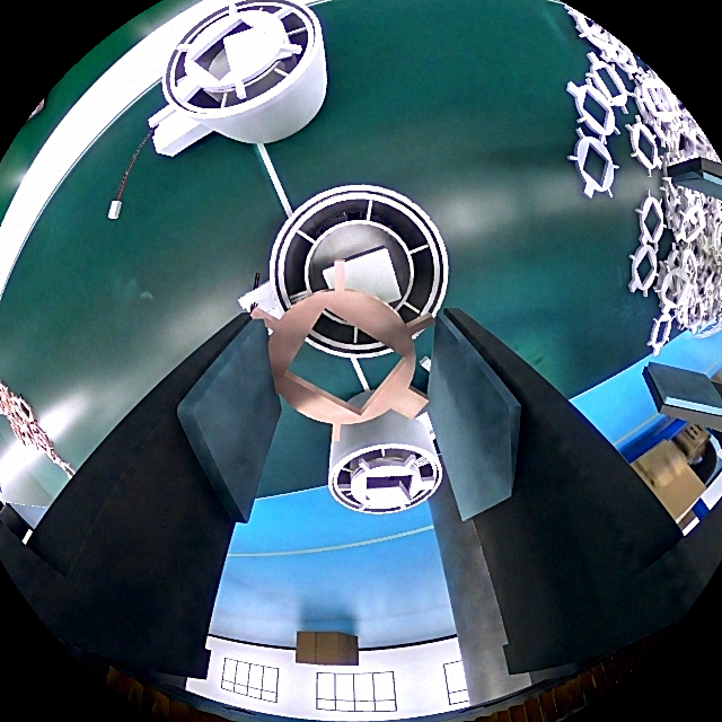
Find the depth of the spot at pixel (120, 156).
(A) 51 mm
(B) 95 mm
(B) 95 mm
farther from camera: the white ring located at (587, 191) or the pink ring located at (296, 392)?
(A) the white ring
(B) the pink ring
(A) the white ring
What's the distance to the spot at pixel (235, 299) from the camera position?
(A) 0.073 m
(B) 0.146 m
(B) 0.146 m
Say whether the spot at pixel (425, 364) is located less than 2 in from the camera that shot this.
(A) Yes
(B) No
(B) No
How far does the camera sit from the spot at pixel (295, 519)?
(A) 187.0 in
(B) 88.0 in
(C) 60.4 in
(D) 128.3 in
(C) 60.4 in
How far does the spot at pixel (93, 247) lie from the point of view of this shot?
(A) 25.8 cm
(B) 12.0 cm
(B) 12.0 cm
